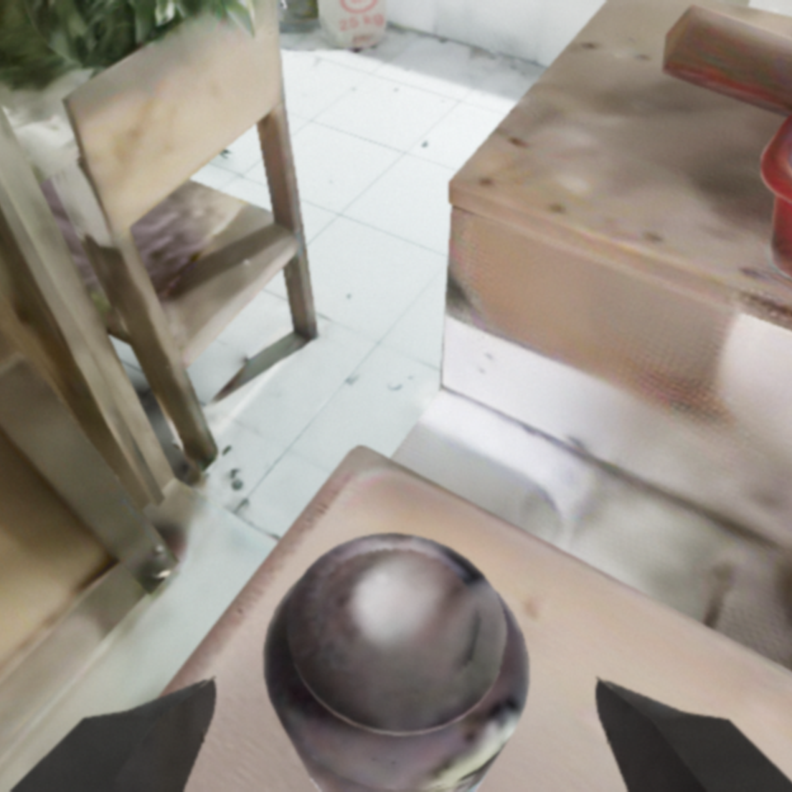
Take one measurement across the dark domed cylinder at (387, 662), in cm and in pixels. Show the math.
True size ≈ 5.1 cm
Opposite edges: (264, 662), (529, 662)
Size in the image = 529 - 264 = 265 px
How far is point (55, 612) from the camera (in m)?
1.163
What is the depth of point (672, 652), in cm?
20.3
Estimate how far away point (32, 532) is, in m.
1.058
